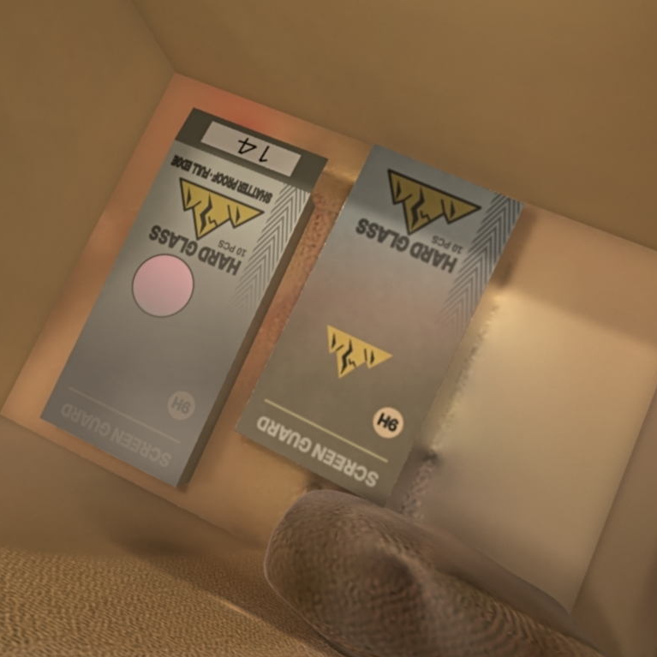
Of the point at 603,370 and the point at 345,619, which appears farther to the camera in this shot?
the point at 603,370

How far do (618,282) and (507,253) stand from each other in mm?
63

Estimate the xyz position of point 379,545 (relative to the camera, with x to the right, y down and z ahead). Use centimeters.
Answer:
(2.2, 9.4, 28.5)

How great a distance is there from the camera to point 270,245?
374 millimetres

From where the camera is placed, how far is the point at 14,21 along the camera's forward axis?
0.277 meters

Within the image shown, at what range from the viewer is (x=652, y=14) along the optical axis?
0.671 feet

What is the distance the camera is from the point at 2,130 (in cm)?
29.9

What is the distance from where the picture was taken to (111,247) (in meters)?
0.410

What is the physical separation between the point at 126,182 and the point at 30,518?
220 mm

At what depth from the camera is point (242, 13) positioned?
1.012ft

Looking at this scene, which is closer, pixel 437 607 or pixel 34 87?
pixel 437 607

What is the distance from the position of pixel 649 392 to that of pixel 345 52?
9.72 inches

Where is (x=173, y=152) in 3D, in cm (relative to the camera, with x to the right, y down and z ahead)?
(-9.4, -10.7, 38.7)

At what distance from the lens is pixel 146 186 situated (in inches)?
16.28

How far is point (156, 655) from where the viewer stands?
0.236m

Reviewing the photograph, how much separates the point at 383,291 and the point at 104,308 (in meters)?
0.164

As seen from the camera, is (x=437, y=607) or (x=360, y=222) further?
(x=360, y=222)
